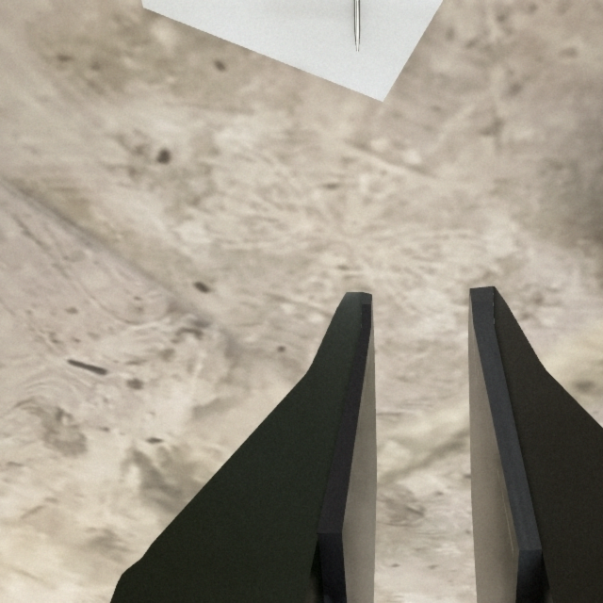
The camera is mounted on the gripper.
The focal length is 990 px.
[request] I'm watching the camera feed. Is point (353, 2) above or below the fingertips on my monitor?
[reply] In the image, point (353, 2) is above the fingertips.
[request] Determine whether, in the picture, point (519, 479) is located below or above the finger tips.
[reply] In the picture, point (519, 479) is below the finger tips.
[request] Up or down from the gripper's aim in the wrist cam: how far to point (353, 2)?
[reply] 0.8 inches up in the tool frame.
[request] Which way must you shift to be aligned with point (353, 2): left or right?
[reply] left
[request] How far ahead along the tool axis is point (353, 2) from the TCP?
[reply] Around 7.7 inches forward.
